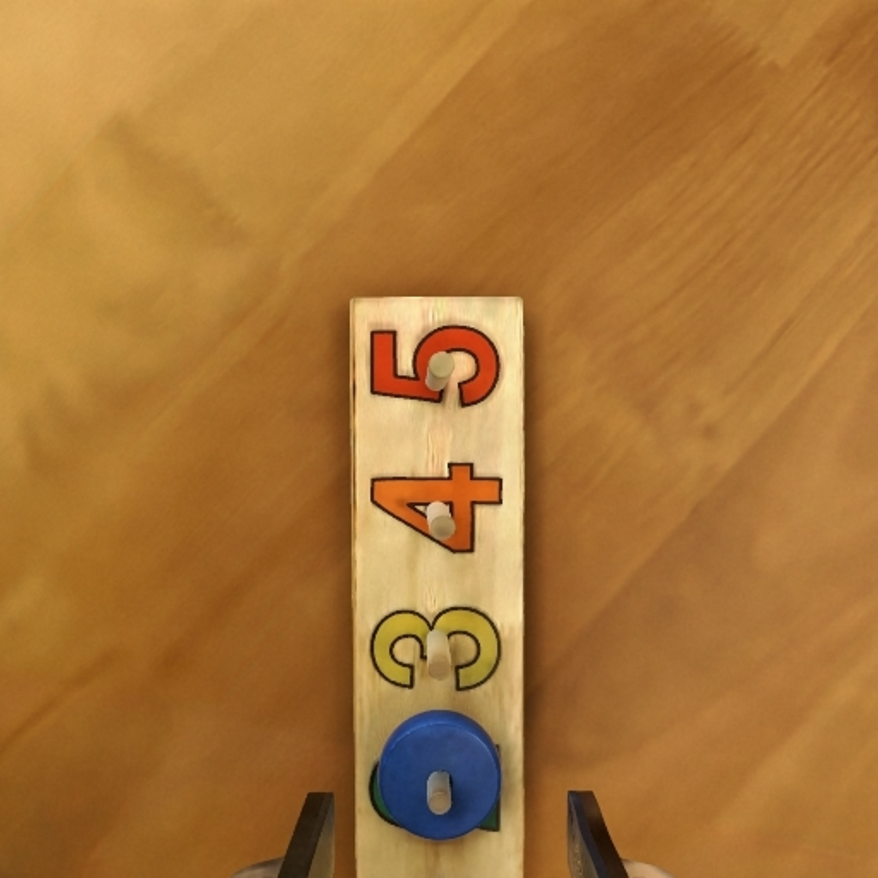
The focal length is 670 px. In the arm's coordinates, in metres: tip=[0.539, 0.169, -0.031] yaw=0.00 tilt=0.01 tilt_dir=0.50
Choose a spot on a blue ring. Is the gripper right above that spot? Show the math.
Blue ring: at (458, 755)
Spot straight below the gripper: (448, 759)
Gap right in the image ≈ 0.003 m
Gap up in the image ≈ 0.007 m
Image right, in the arm's axes = (cos(yaw), sin(yaw)) = (cos(0.00), sin(0.00)) = (1.000, 0.000)
Image up, in the arm's axes = (-sin(yaw), cos(yaw)) = (0.000, 1.000)
Move = gap right × image right + gap up × image up = 0.003 × (1.000, 0.000) + 0.007 × (0.000, 1.000) = (0.003, 0.007) m
Target = tip + move = (0.539, 0.169) + (0.003, 0.007) = (0.542, 0.176) m
Length of the move = √(0.003² + 0.007²) = 0.008 m
Lined up (within 0.02 m)? 0.008 < 0.02, so yes
